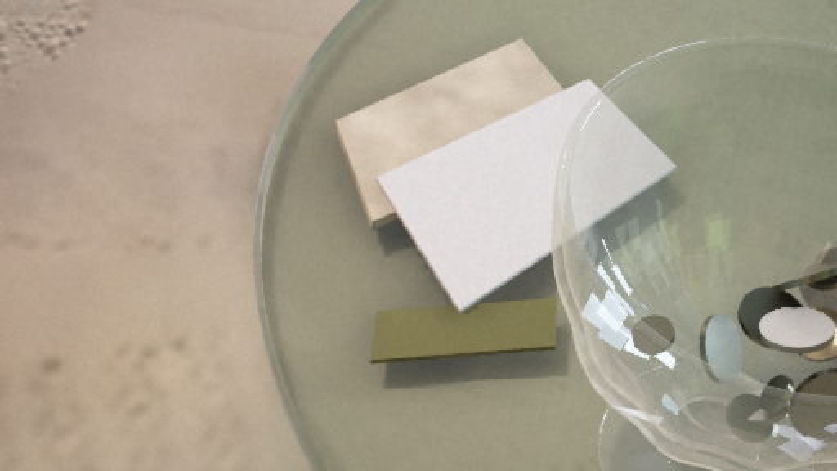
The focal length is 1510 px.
How far back from the lens is the beige rectangular slab?
=> Approx. 459 millimetres
Looking at this picture, how long is the thin flat rectangular strip?
=> Approx. 49 millimetres
